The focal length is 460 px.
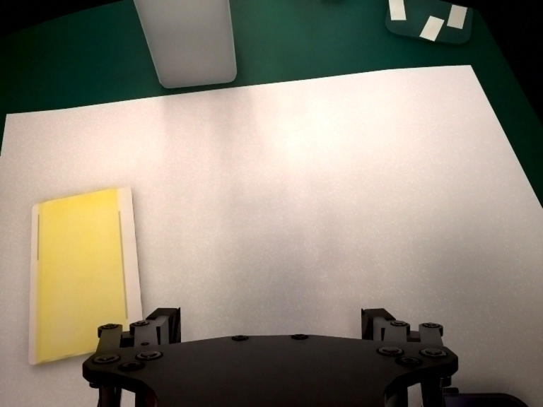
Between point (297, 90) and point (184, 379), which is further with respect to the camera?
point (297, 90)

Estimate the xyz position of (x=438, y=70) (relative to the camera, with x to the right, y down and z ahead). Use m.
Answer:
(0.104, -0.083, 0.289)

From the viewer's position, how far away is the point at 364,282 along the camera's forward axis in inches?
8.99

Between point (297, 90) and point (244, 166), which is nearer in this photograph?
point (244, 166)

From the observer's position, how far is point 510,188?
0.821 ft

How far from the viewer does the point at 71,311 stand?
0.722ft

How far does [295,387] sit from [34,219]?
0.659 feet

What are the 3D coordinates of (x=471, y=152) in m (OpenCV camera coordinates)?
(0.113, -0.029, 0.261)

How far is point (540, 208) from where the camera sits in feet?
0.802

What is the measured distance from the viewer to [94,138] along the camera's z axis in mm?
272

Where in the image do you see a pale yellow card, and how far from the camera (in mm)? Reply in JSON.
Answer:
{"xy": [65, 314], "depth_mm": 220}

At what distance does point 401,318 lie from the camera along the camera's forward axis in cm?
22.0

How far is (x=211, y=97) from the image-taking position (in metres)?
0.284

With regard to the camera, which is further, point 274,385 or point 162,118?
point 162,118

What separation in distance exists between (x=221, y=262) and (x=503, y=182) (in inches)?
6.23

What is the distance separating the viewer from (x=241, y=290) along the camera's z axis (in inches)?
8.98

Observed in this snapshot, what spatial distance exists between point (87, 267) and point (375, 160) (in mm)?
163

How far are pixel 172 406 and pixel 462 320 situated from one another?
17.3 cm
